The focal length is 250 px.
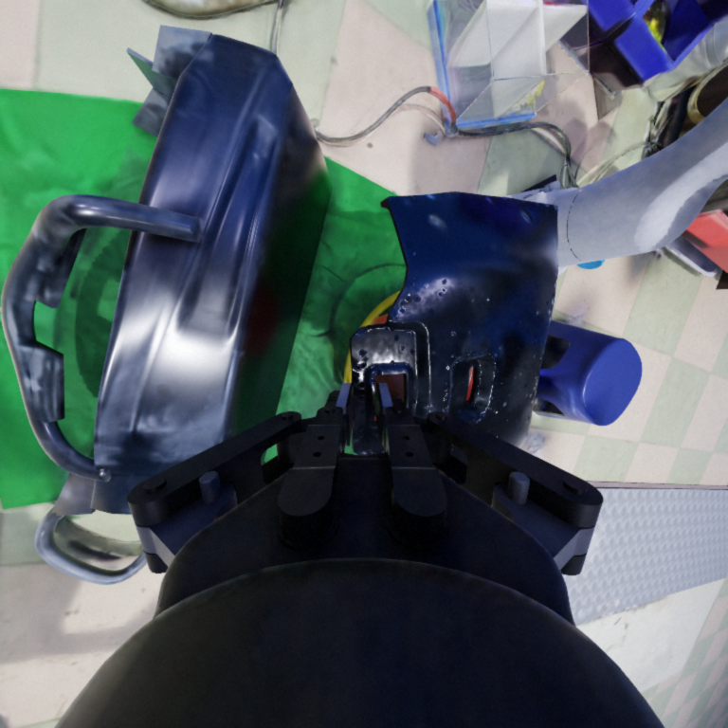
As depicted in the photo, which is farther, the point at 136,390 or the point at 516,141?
the point at 516,141

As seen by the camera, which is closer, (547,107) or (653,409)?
(547,107)

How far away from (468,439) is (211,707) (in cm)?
8.9

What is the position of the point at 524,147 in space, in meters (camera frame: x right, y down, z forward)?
(0.311, -0.420, 0.483)

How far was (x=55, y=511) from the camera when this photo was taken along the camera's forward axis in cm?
32.0

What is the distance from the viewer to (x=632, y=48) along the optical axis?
427 mm

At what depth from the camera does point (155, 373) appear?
9.60 inches

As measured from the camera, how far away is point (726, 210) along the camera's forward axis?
0.51 meters

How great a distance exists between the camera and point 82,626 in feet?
1.28

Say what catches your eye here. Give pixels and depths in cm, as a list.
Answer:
- bin (615, 58): 44.6 cm
- electric cable (445, 99): 36.3 cm
- blue plastic stool (613, 374): 48.3 cm

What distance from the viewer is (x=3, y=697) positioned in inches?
14.75

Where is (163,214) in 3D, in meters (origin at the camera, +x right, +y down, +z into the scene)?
(-0.165, -0.123, 0.205)

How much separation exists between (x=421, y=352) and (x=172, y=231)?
0.757 ft

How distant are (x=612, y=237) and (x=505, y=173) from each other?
25.9 cm

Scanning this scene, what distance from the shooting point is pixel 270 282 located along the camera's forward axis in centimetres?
29.1

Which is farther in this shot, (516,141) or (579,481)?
(516,141)

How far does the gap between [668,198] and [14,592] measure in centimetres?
97.4

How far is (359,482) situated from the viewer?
72 mm
